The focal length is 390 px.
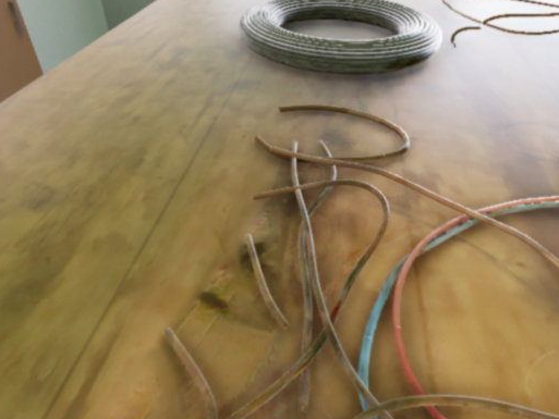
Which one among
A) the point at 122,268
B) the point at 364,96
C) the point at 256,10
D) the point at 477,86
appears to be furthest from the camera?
the point at 256,10

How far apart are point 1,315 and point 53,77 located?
0.324 meters

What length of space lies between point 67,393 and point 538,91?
0.510 meters

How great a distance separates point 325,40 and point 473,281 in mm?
322

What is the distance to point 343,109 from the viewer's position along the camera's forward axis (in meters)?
0.384

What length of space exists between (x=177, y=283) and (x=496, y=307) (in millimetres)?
179

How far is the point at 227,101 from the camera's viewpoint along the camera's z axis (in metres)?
0.400

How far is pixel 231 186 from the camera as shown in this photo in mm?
294

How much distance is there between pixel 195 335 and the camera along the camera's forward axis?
0.650 ft

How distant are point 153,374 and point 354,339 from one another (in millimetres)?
101

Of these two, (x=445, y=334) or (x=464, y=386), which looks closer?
(x=464, y=386)

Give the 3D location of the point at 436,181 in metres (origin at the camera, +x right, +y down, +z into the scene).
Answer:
(0.121, -0.022, 0.308)

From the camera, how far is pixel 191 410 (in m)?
0.170

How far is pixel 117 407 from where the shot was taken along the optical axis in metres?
0.169

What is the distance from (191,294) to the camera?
0.217 m

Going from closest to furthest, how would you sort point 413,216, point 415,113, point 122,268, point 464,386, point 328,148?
1. point 464,386
2. point 122,268
3. point 413,216
4. point 328,148
5. point 415,113

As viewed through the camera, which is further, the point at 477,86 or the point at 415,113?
the point at 477,86

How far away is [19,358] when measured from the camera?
18.4 centimetres

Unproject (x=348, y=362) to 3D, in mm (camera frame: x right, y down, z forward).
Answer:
(30, 69, 175)

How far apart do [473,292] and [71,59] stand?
19.61 inches

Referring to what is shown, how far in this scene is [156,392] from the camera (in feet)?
0.575

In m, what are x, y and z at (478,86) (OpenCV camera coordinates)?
(0.221, -0.136, 0.447)

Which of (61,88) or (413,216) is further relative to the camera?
(61,88)
